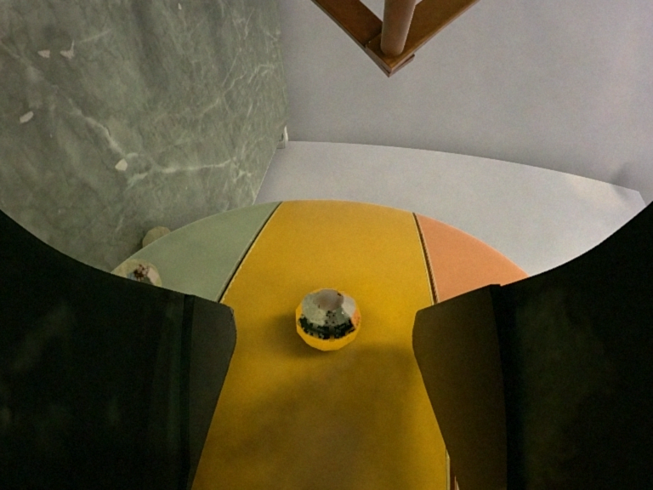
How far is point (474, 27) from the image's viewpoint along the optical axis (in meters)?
0.368

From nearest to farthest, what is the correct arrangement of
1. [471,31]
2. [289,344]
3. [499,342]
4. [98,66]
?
[499,342], [289,344], [98,66], [471,31]

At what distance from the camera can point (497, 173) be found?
0.532 meters

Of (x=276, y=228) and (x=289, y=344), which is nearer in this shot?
(x=289, y=344)

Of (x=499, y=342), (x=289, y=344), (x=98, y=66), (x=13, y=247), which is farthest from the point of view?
(x=98, y=66)

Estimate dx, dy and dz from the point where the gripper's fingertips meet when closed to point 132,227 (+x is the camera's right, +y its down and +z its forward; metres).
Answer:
(-0.127, -0.028, 0.090)

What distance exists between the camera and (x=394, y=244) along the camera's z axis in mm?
150

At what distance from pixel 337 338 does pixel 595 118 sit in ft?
2.205

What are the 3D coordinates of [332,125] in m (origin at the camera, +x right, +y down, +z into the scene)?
(0.012, -0.224, 0.564)

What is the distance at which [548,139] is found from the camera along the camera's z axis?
0.490 meters

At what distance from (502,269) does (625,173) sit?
2.364 feet

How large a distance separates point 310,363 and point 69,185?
0.479 feet

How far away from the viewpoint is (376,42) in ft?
0.488

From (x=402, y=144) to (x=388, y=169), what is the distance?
3.07 inches

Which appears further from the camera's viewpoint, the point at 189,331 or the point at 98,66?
the point at 98,66

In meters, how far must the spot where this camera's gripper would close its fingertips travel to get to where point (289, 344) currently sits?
0.022

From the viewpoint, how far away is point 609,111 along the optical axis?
1.303ft

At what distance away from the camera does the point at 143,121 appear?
0.173m

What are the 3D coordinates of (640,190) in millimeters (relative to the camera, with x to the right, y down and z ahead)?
(789, -136, 504)

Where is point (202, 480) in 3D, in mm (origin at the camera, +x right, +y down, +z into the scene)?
(-32, 61, 62)

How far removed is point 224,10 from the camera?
0.784 feet

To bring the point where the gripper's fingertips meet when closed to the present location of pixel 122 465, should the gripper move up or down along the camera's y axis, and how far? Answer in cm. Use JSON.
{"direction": "down", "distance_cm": 1.8}

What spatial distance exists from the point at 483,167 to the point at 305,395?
586 mm

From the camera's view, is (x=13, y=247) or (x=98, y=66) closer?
(x=13, y=247)

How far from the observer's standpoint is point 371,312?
11.1 cm

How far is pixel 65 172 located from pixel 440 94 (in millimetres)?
533

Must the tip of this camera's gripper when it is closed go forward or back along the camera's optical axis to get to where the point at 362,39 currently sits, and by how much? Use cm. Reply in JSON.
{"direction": "forward", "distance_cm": 6.8}
